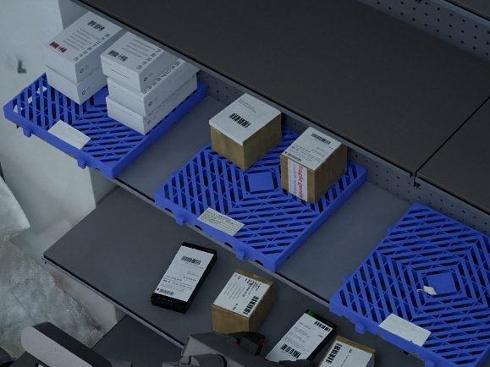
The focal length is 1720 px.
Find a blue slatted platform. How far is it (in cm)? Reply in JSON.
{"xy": [224, 233], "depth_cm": 327.0}
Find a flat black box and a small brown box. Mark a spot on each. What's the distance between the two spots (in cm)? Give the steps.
Flat black box: at (181, 293), depth ≈ 377.3 cm
Small brown box: at (244, 139), depth ≈ 331.5 cm
Difference in the image plane ≈ 33.2 cm
Depth difference = 377.3 − 331.5 = 45.8 cm
Total distance = √(difference in the image plane² + depth difference²) = √(33.2² + 45.8²) = 56.6 cm
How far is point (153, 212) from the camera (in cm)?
397.4
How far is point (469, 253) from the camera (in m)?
3.214
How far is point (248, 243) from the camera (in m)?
3.263
